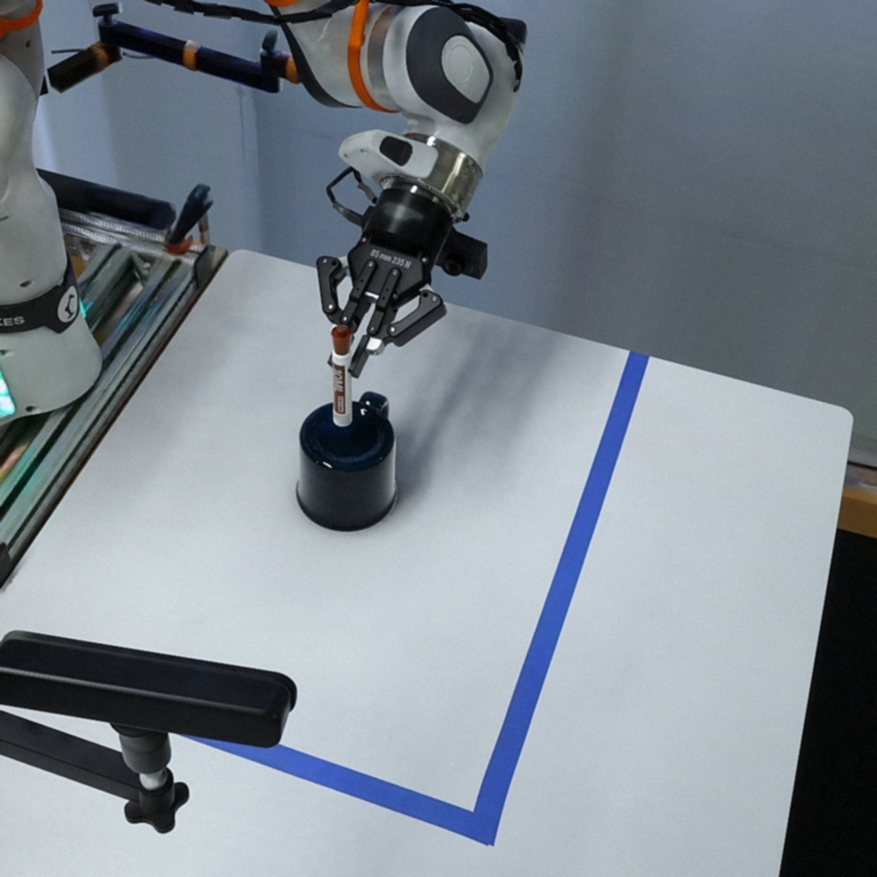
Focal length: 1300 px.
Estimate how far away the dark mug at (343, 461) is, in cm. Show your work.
Real span: about 9.4 cm
Opposite edges: (298, 462), (394, 460)
Span in pixels = sqrt((394 - 298)^2 + (462 - 460)^2) = 96 px
Distance = focal length * real span / span in pixels = 1300 * 9.4 / 96 = 127.3 cm
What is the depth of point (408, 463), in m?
1.382
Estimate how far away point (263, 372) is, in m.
1.459
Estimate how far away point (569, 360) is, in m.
1.500
